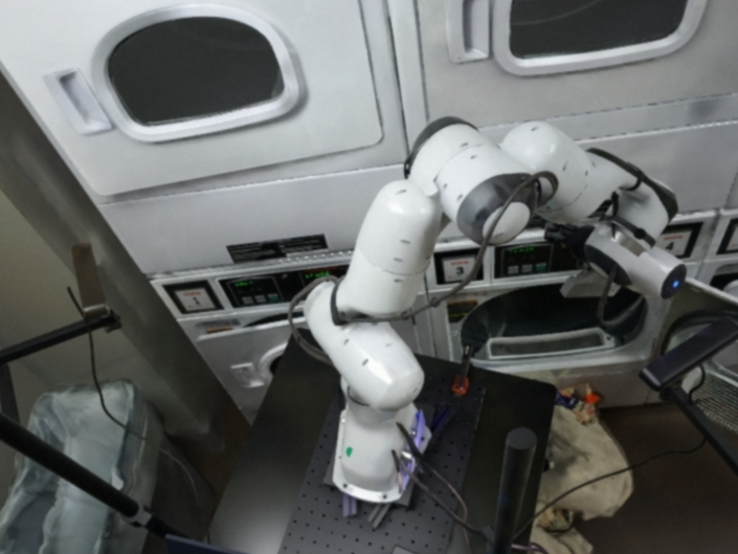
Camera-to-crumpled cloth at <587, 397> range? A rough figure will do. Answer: 219 centimeters
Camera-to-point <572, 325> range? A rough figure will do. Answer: 236 centimeters
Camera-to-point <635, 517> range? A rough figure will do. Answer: 227 centimeters
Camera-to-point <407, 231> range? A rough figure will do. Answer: 92 centimeters
